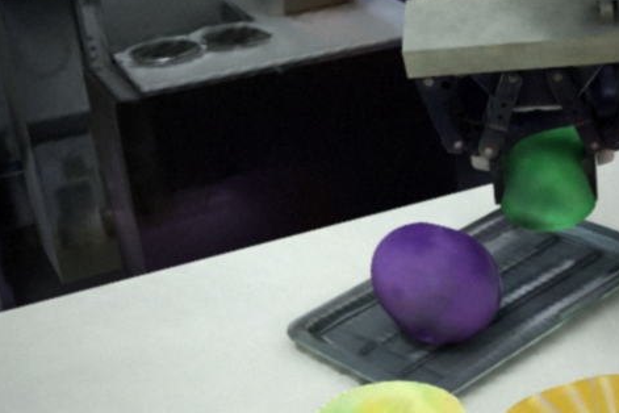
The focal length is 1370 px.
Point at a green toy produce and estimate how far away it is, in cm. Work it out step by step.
Position in the image: (547, 165)
Opposite edges: (531, 135), (555, 231)
Apparent size = √((555 − 531)² + (231 − 135)²) = 99 px
Actual size ≈ 6.1 cm
Distance = focal length × actual size ÷ apparent size = 1370 × 6.1 ÷ 99 = 84.4 cm
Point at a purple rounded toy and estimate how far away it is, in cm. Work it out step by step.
Position in the image: (451, 286)
Opposite edges: (372, 282), (501, 282)
Apparent size = 501 − 372 = 129 px
Actual size ≈ 8.0 cm
Distance = focal length × actual size ÷ apparent size = 1370 × 8.0 ÷ 129 = 85.0 cm
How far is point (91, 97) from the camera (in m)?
2.634
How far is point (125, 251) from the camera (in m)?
2.724
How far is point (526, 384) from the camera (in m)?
0.804
